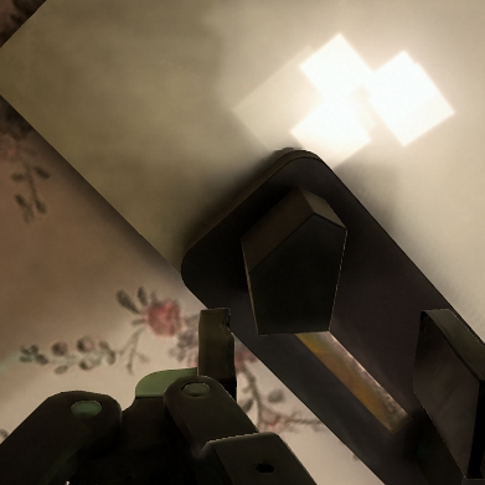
The off-center distance of the point at 324,376 from the gripper centerline is 14 mm right.
In the pointing direction, the distance still to close between the jaws and the point at 104,367 is 82 mm.
Measured sideways from the fingers, the position of the point at 189,336 is 33 mm left.
Relative to the end effector, the point at 104,367 falls on the left.
